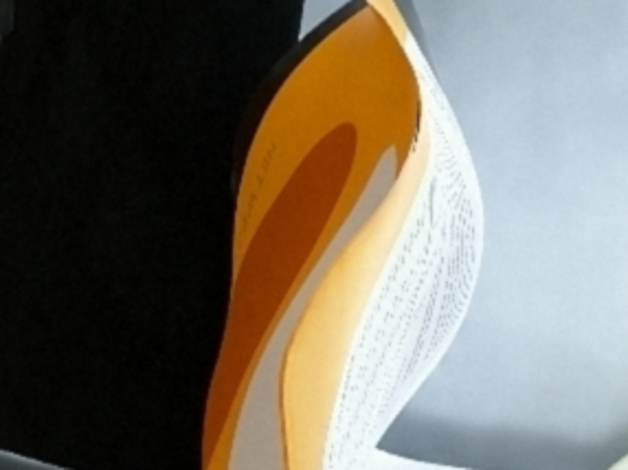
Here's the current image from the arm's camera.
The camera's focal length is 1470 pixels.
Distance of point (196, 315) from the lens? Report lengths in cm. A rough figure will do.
About 30cm.
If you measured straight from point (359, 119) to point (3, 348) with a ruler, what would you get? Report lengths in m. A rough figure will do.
About 0.07m.
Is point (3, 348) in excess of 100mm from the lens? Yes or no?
Yes.
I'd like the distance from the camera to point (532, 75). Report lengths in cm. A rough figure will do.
About 42cm.
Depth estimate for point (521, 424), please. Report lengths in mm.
About 498mm.
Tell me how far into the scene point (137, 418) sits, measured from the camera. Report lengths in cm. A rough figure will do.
About 27cm.
